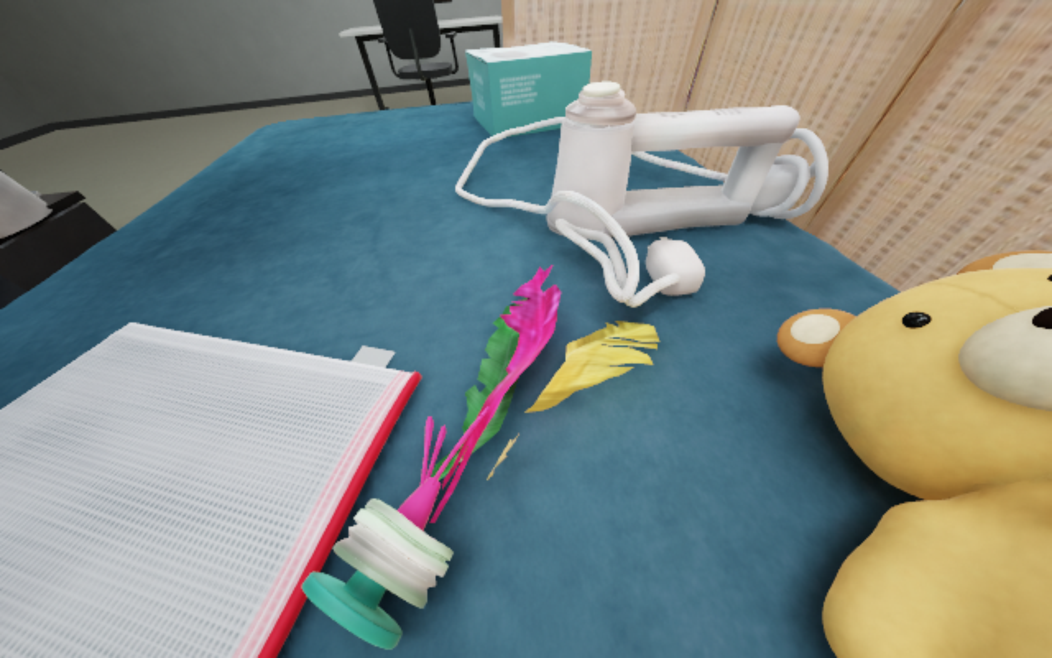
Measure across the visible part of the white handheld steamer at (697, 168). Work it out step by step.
Real size ≈ 21.7 cm
Edges: (559, 150), (825, 186)
Apparent size = sqrt((825 - 559)^2 + (186 - 150)^2) = 268 px
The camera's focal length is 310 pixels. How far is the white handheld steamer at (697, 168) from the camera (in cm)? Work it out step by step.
Depth = focal length * real size / apparent size = 310 * 21.7 / 268 = 25.1 cm
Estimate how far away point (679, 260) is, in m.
0.222
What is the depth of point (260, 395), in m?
0.183
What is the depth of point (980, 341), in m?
0.095
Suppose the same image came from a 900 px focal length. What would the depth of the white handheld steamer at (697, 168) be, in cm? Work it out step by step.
Depth = focal length * real size / apparent size = 900 * 21.7 / 268 = 72.9 cm
